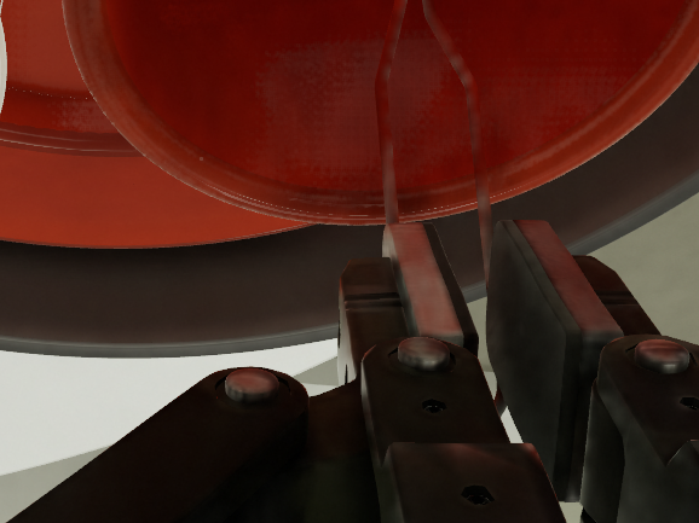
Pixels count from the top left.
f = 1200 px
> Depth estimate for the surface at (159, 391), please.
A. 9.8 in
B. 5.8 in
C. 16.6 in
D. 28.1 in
C
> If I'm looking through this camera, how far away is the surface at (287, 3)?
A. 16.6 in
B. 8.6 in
B
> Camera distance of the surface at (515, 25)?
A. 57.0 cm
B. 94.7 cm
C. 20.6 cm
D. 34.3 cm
C
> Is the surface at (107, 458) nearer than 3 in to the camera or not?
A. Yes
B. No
B
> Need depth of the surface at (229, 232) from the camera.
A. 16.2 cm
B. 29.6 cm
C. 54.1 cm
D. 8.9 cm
B
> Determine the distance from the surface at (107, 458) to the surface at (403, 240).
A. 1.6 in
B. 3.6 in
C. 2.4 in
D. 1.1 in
C
